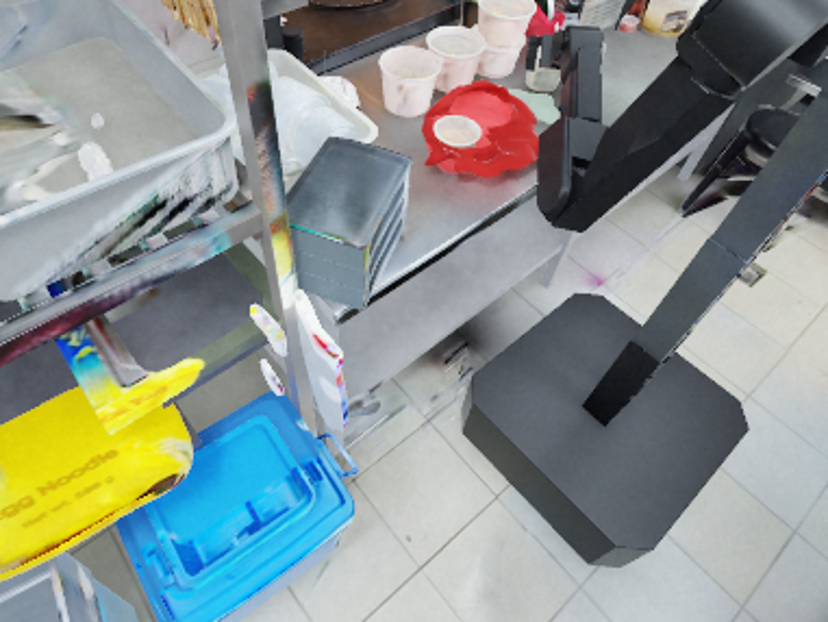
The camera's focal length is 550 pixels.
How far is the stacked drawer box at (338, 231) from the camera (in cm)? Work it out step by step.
Actual span: about 27.9 cm
Endpoints: (317, 295), (368, 143)
Span in the image = sqrt((368 - 317)^2 + (295 - 143)^2) = 160 px
Depth = focal length * actual span / span in the image = 550 * 27.9 / 160 = 95.9 cm
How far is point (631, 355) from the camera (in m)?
1.284
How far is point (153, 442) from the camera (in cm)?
94.8
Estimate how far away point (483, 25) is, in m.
1.324
